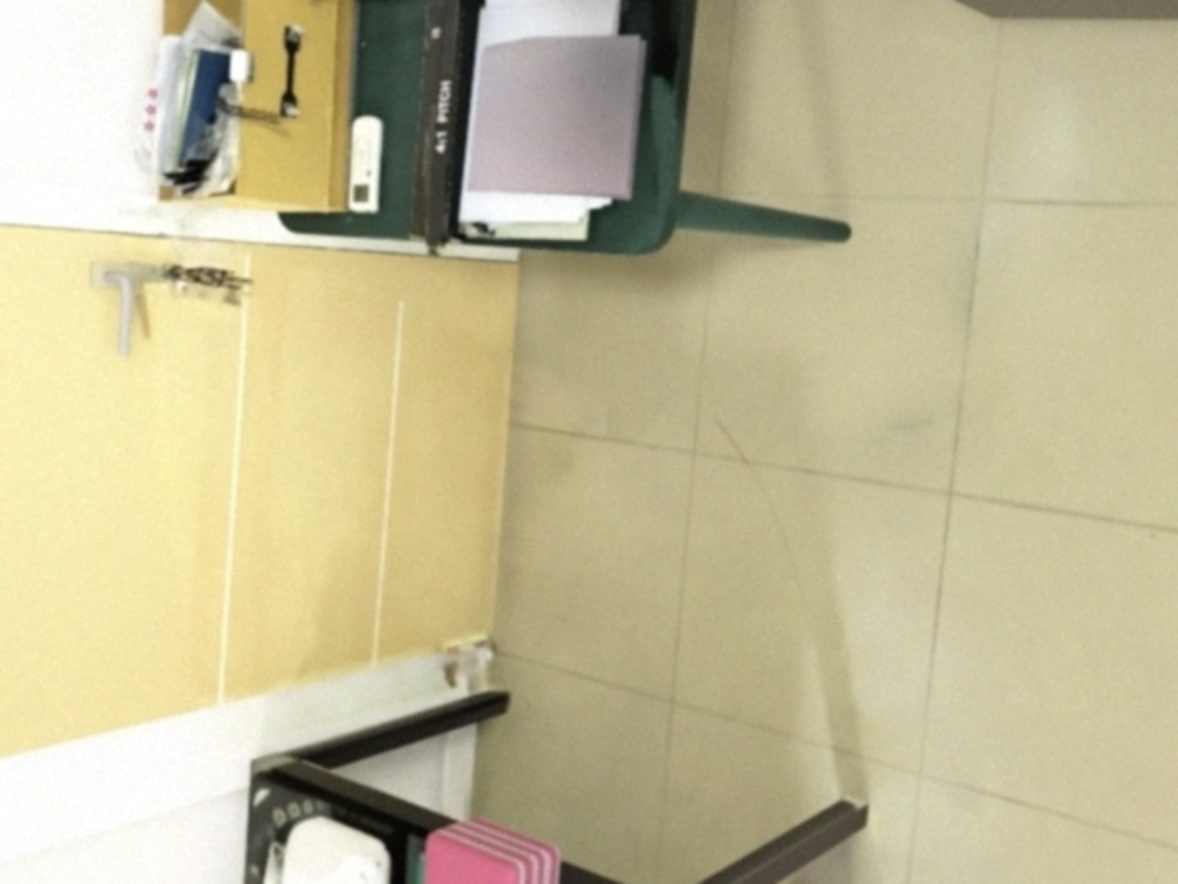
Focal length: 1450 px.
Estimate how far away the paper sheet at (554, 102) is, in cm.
204.5
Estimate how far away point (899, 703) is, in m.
2.576
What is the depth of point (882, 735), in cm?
259.8
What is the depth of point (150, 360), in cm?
237.6
